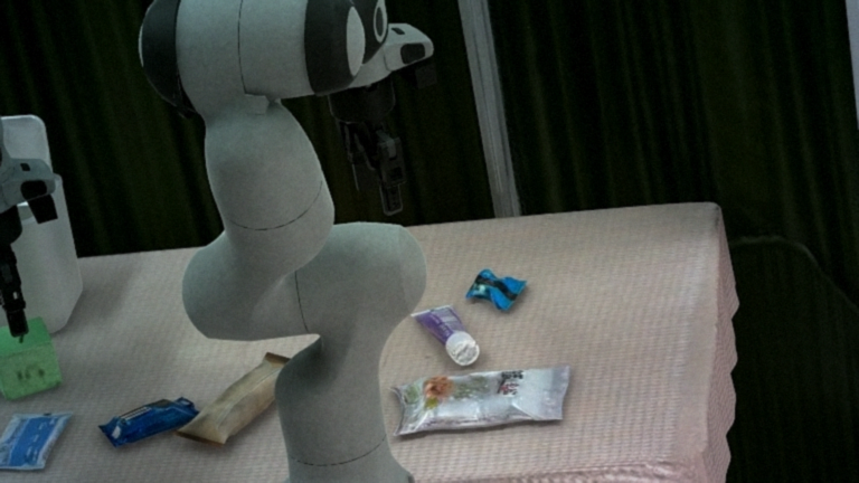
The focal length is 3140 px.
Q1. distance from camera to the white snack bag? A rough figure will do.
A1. 3.6 meters.

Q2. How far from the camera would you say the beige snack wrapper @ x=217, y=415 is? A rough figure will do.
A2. 3.7 meters.

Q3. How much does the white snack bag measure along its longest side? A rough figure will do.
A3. 0.2 meters.

